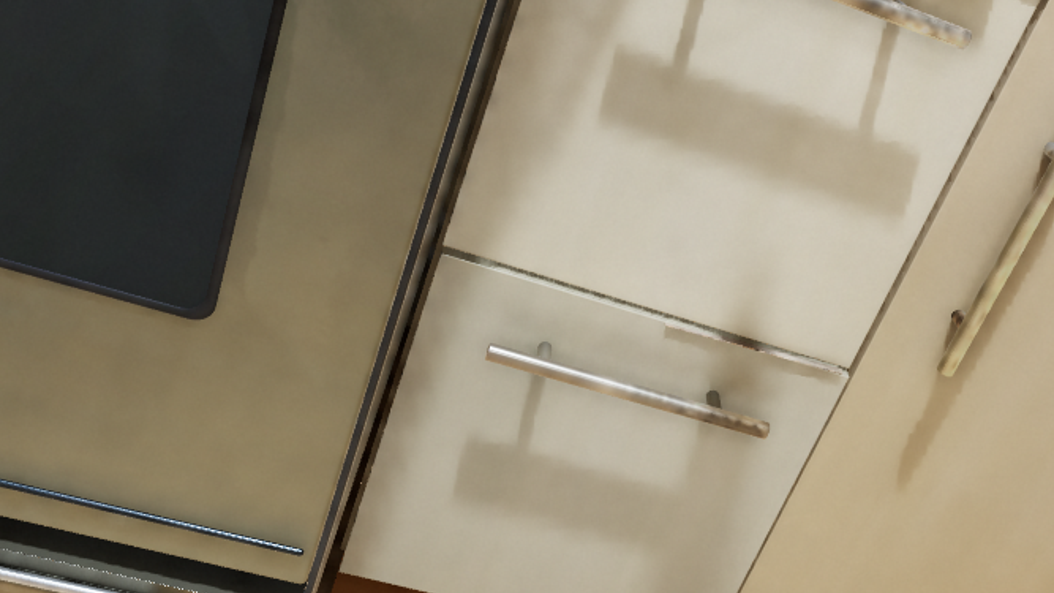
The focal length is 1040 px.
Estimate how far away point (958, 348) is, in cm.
70.3
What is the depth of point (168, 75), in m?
0.498
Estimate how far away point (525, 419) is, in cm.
73.5
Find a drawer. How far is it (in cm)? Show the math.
Position in the image: (801, 124)
Endpoints: (515, 17), (939, 191)
Size in pixels = sqrt((939 - 515)**2 + (191 - 17)**2) = 458 px
True size ~ 29.4 cm
Depth = focal length * true size / size in pixels = 1040 * 29.4 / 458 = 66.8 cm
